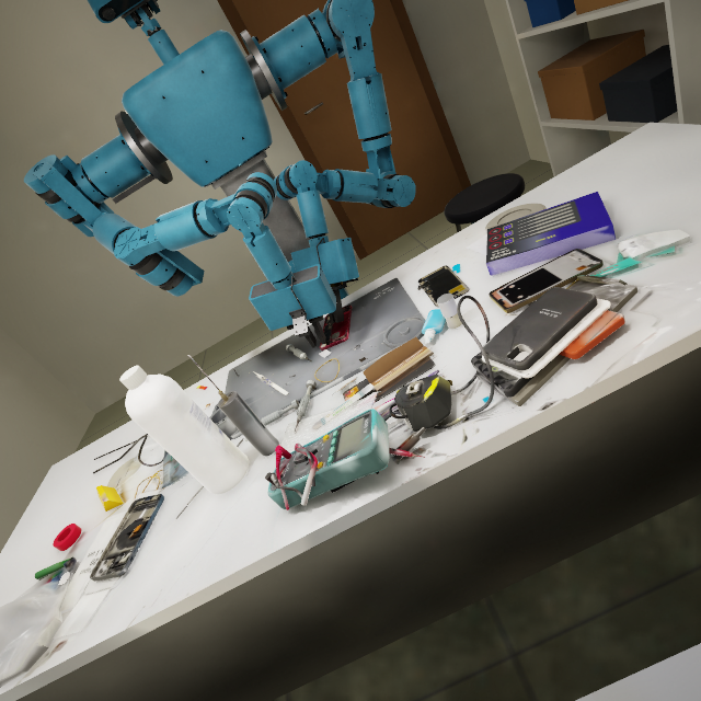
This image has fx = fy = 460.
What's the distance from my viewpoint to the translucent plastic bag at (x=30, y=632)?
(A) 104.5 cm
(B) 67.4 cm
(B)
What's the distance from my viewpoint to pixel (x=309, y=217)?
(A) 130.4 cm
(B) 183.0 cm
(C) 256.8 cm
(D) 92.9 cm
(D)
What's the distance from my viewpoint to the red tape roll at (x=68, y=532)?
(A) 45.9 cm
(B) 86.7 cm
(B)
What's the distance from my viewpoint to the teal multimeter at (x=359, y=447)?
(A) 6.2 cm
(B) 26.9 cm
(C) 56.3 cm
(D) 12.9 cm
(C)
